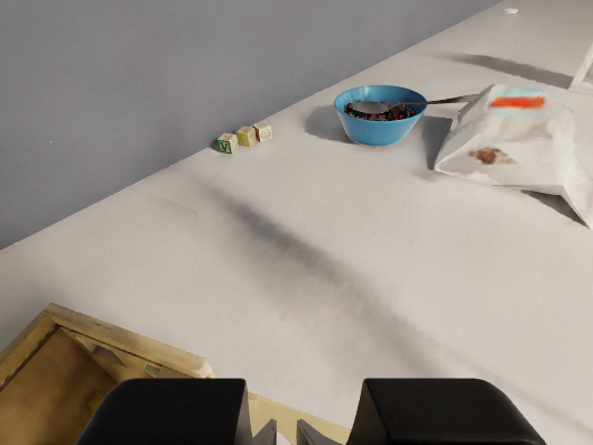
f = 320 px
Question: For this image, determine the depth of the white bag at (487, 148). Measure in centimetres. Don't use digits.
Answer: Fifty-four centimetres

Question: hey which is further back, point (87, 363) or the blue bowl at (353, 126)
Answer: The blue bowl at (353, 126)

Question: I want the depth gap: how far behind point (385, 262) is point (473, 52)? Measure in centimetres. Don't use digits.
Answer: Sixty centimetres

Question: Could you check if point (331, 280) is closer to the camera than 70 centimetres?
Answer: Yes

Question: Identify the one closer to the camera: point (395, 92) or point (308, 275).
Answer: Point (308, 275)

